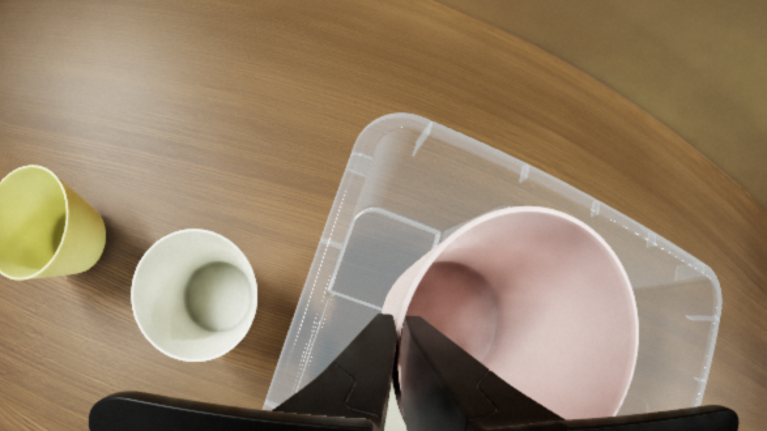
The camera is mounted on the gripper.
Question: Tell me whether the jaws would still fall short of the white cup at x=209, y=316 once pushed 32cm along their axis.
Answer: Nope.

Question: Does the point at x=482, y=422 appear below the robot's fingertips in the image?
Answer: Yep.

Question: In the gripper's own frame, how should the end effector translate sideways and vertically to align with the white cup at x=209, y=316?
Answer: 12.5cm to the left and 9.3cm down.

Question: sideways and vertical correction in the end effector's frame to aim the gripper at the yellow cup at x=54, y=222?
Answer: 26.5cm to the left and 1.9cm down.

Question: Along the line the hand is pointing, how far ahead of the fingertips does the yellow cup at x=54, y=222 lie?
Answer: 18.2cm.

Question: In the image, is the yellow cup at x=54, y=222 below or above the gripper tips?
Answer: Above.

